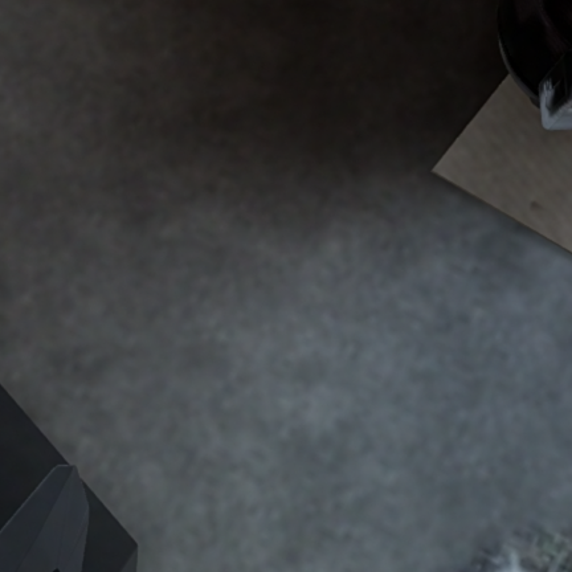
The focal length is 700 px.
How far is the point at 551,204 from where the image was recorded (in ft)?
1.311

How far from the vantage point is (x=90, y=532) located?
325 mm

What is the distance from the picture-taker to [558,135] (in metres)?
0.402

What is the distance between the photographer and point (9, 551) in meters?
0.097

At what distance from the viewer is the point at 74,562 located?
0.117 meters

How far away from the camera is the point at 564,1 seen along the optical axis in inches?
11.85

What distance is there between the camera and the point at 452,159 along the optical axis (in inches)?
15.79

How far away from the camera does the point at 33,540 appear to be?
0.099 m

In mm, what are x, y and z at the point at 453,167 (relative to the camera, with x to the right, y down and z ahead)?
(97, -69, 401)

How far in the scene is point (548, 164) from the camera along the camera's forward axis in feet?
1.315

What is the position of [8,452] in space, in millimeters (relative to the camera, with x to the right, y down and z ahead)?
(-122, 72, 316)

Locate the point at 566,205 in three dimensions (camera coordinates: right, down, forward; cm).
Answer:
(16.2, -4.7, 40.0)
